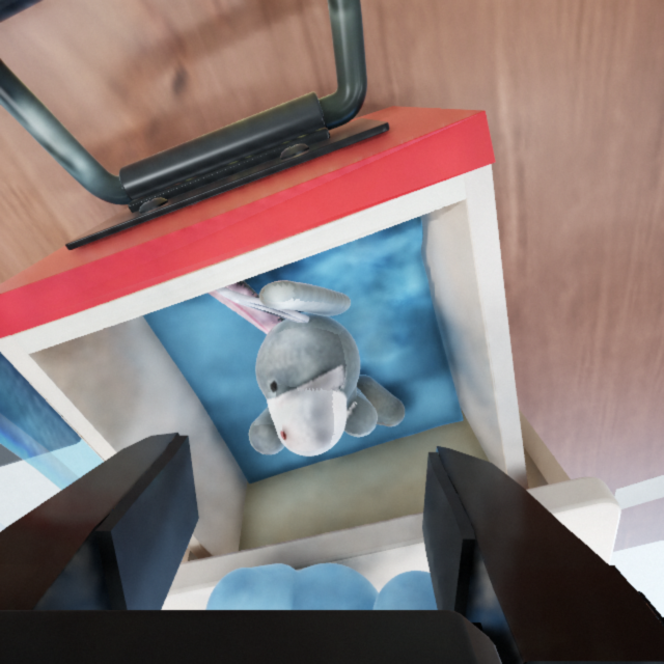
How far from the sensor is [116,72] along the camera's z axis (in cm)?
13.2

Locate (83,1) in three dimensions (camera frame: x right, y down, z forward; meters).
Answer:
(-0.079, -0.106, 0.122)

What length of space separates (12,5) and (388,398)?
151 mm

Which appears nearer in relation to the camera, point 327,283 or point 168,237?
point 168,237

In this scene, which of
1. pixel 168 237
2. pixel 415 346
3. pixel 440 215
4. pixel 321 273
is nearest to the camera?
pixel 168 237

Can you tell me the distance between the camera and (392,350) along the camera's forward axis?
0.492 feet

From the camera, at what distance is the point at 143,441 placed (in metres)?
0.080

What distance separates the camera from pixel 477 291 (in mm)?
90

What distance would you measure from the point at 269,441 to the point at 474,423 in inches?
3.26

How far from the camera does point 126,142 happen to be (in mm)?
143

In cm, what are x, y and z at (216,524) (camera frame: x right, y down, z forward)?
(-4.3, 7.1, 14.1)

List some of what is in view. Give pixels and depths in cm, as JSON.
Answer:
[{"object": "grey plush toy", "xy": [316, 379], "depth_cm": 10.6}]

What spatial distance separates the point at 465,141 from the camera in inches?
2.86

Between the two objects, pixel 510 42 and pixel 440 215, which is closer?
pixel 440 215

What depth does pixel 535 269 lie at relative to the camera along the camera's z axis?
0.594 ft

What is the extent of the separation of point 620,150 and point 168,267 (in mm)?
181

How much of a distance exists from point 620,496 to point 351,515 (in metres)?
0.245

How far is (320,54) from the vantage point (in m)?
0.134
